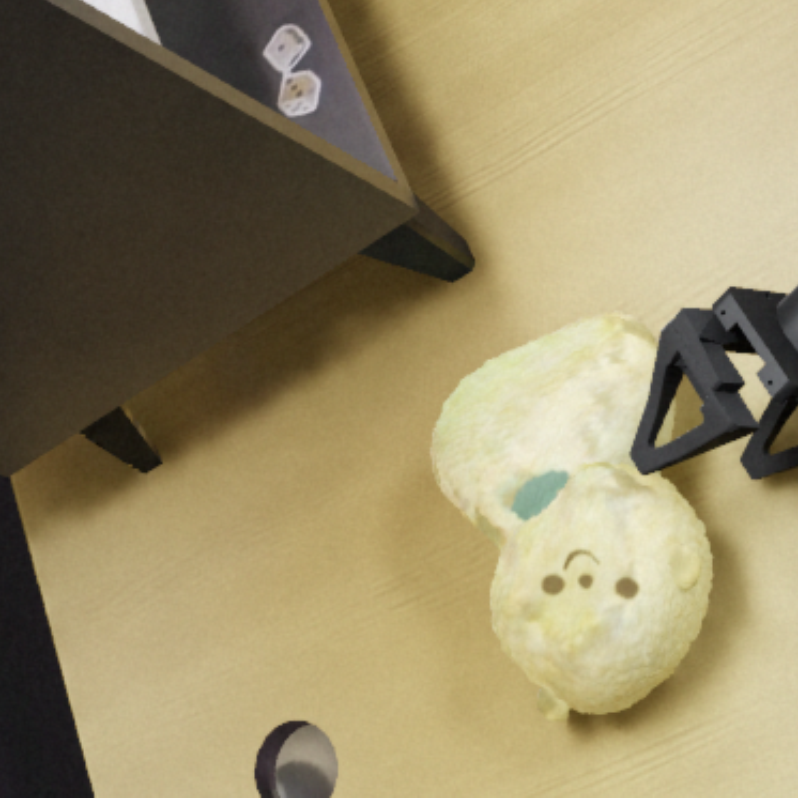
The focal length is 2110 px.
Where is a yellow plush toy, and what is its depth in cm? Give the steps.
Pixel: (597, 546)
Endpoints: (529, 342), (622, 709)
Apparent size = sqrt((622 - 529)^2 + (709 - 342)^2) = 379 px
True size: about 20.3 cm
Depth = focal length * true size / apparent size = 2110 * 20.3 / 379 = 113.0 cm
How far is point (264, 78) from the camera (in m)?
1.242
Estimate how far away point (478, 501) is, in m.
1.148
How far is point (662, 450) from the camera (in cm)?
106.5
